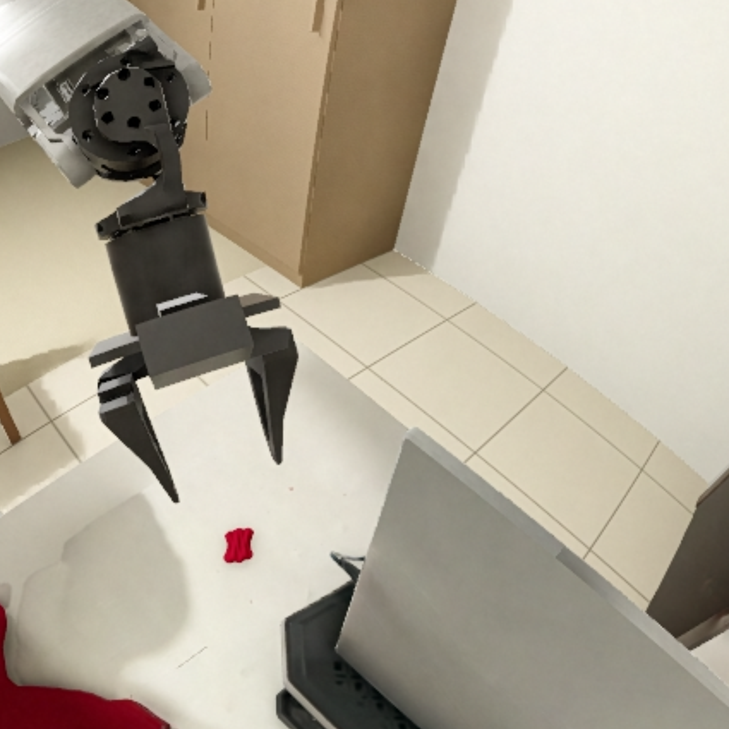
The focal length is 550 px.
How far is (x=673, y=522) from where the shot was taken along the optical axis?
154.8 cm

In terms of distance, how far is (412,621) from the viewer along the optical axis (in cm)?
21.8

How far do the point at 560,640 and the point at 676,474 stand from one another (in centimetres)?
190.9

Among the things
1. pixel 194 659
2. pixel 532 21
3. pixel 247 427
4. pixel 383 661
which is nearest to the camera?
pixel 383 661

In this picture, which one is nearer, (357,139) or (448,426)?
(448,426)

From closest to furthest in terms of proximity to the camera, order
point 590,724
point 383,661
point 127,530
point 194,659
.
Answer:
1. point 590,724
2. point 383,661
3. point 194,659
4. point 127,530

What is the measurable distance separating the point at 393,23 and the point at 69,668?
5.956ft

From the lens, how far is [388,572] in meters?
0.209

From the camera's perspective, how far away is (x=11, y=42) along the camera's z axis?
0.244m

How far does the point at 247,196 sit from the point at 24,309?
3.053 ft

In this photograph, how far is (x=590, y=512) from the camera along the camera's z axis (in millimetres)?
1516

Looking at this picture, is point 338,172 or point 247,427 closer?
point 247,427

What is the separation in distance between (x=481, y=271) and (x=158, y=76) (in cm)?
196.7

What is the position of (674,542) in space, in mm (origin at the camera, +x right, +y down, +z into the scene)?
(1005, 526, 1487)

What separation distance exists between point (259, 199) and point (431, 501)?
76.75 inches

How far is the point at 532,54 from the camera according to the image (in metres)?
1.571

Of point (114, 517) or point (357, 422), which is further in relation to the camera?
point (357, 422)

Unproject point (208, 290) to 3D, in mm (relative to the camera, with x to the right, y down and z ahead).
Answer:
(-81, -40, 277)

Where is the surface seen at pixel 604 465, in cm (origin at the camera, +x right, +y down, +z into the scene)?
(79.8, 30.9, 166.9)

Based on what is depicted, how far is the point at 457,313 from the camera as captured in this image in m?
2.113

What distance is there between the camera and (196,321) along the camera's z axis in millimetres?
205

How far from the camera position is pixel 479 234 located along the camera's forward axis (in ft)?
6.710

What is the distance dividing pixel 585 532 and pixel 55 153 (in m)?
1.576
